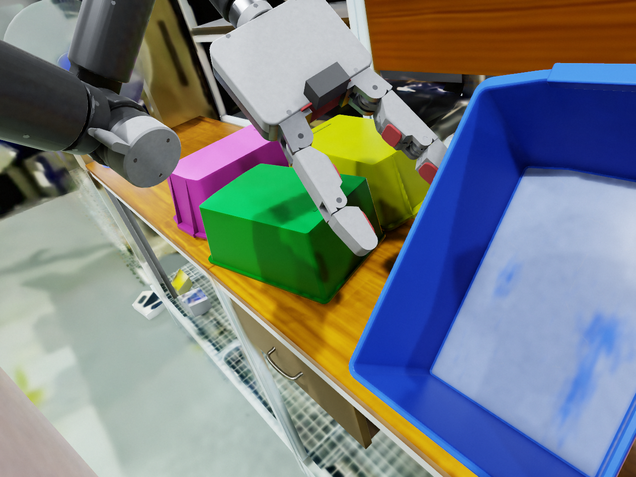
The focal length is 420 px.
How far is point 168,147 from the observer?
0.46 metres

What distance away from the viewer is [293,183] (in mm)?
801

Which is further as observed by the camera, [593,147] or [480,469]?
[593,147]

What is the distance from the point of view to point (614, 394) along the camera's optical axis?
38.1 cm

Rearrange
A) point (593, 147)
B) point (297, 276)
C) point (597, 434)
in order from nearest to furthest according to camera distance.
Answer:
point (597, 434)
point (593, 147)
point (297, 276)

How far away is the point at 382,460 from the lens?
1248 mm

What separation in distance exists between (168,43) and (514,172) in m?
1.65

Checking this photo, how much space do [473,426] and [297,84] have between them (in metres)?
0.38

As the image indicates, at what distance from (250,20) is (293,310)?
1.483 ft

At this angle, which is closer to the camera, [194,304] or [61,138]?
[61,138]

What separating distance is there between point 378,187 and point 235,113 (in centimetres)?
137.7

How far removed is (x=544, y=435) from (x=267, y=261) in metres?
0.50

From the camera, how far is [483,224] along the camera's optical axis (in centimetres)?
47.7

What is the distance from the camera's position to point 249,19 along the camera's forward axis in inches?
17.48

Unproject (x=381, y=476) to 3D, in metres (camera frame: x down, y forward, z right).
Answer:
(0.695, 1.212, 0.185)

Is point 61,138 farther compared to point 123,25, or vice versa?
point 123,25

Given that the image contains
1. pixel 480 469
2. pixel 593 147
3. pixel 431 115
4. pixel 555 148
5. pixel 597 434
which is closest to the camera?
pixel 480 469

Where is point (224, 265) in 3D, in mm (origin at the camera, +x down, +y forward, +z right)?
(56, 859, -193)

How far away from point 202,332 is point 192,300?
0.541 ft

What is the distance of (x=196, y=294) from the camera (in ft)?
6.50

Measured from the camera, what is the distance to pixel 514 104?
40.7 centimetres

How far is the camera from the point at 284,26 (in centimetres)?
44.6

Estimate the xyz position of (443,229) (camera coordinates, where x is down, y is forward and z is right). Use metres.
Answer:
(-0.010, 0.437, 0.132)
